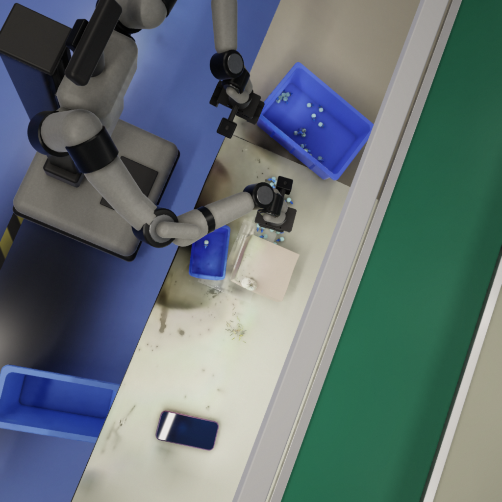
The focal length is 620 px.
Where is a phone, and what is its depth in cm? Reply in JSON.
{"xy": [197, 433], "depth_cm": 169.3}
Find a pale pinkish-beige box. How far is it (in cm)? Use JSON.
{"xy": [271, 281], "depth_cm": 173.7}
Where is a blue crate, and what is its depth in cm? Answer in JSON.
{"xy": [288, 117], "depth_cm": 186.0}
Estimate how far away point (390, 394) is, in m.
1.832
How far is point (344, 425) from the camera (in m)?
1.794
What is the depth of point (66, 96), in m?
1.279
